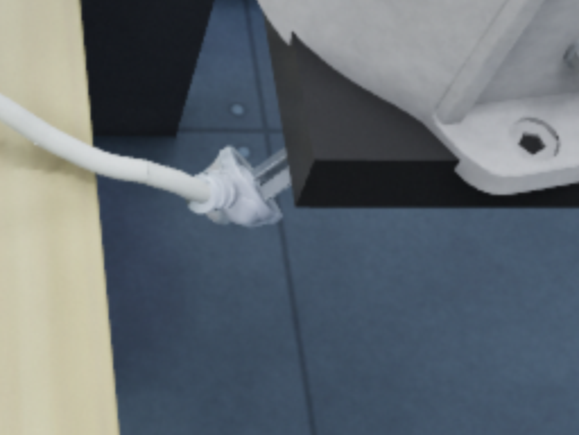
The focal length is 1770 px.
By my estimate, the white power cord seen at (175, 182) is 0.56 m from the camera.
By my estimate, the spot at pixel (16, 288) is 0.53 m from the camera.
By my estimate, the spot at pixel (308, 309) is 1.38 m from the camera.
By my estimate, the spot at pixel (457, 250) is 1.44 m from the camera.
By my estimate, the spot at pixel (274, 325) is 1.37 m from the camera.
By my estimate, the spot at pixel (297, 402) is 1.34 m from the camera.
The depth of the spot at pixel (426, 277) is 1.42 m.
Looking through the camera, the spot at pixel (530, 225) is about 1.47 m away.
